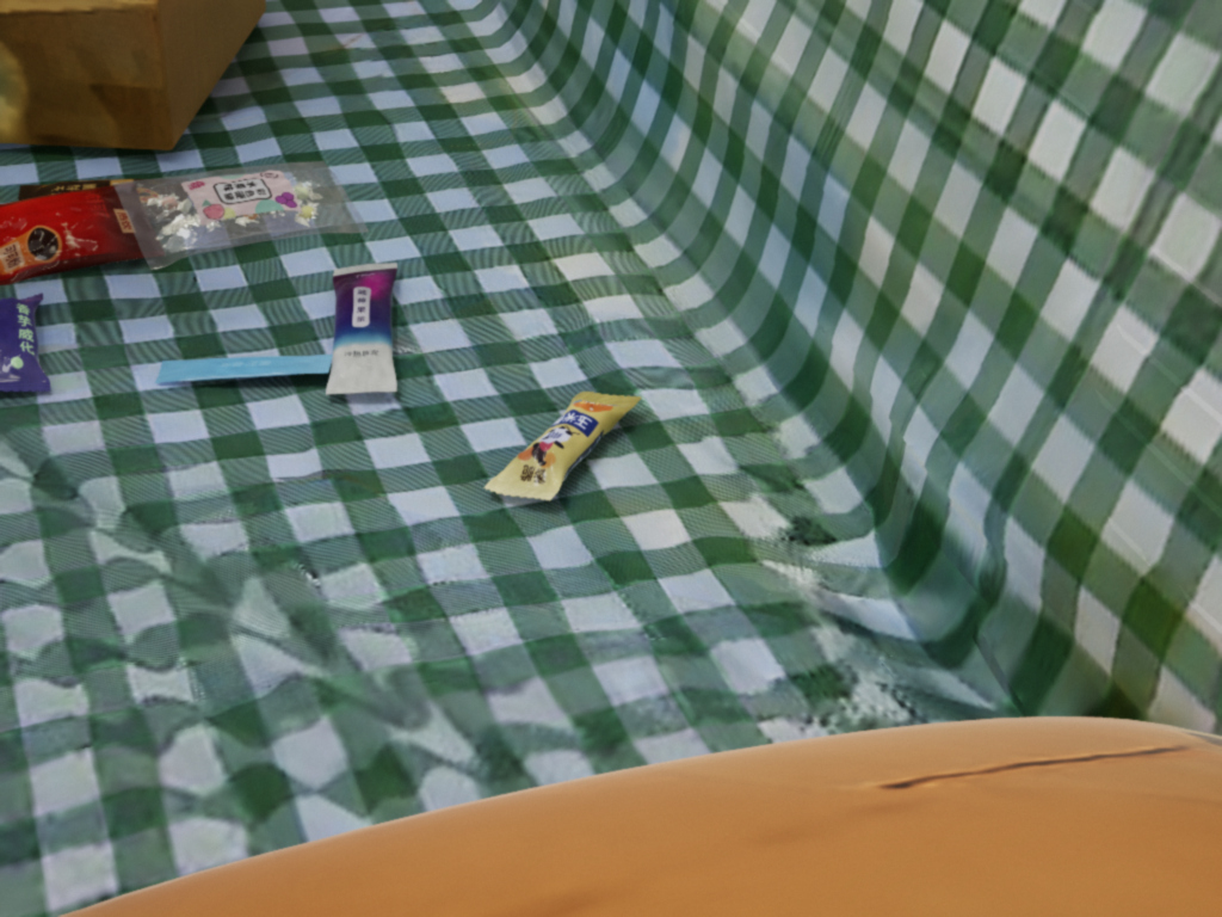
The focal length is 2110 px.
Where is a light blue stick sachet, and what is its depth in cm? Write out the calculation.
Position in the image: (320, 365)
Edge pixels: (159, 371), (330, 363)
Size in the image = √((330 - 159)² + (371 - 363)²) = 171 px
Real size ≈ 9.9 cm
Depth = focal length · real size / size in the image = 2110 · 9.9 / 171 = 122.2 cm
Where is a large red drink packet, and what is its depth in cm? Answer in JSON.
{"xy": [105, 237], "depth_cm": 132.5}
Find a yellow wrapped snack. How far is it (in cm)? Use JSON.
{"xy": [549, 465], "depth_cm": 111.0}
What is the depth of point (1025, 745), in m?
0.713
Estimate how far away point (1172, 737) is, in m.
0.741
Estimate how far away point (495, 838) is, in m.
0.671
